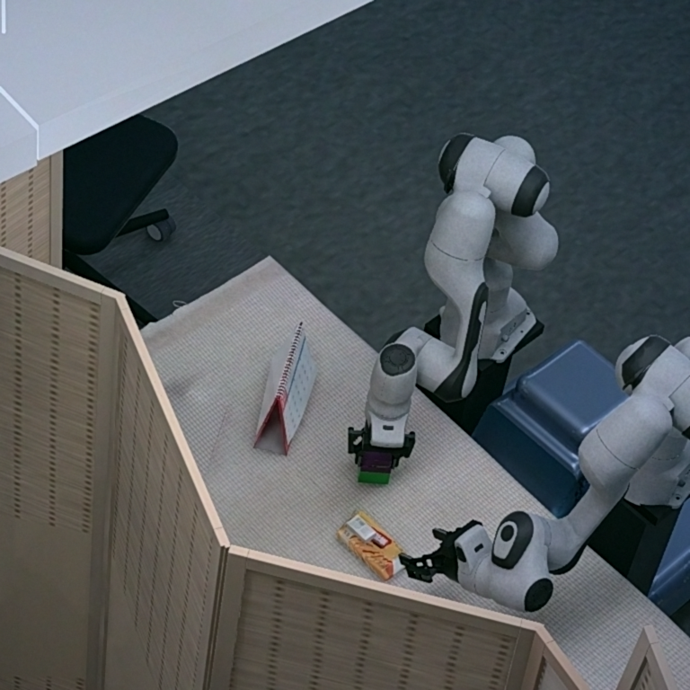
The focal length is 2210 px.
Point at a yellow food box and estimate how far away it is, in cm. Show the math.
Position in the image: (378, 561)
Edge pixels: (361, 559), (386, 532)
Size in pixels = √((386 - 361)² + (559 - 532)²) = 37 px
Actual size ≈ 7.7 cm
Distance from the camera = focal length × actual size / size in pixels = 2210 × 7.7 / 37 = 459.9 cm
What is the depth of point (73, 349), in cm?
363.4
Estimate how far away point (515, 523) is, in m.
4.047
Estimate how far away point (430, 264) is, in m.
4.197
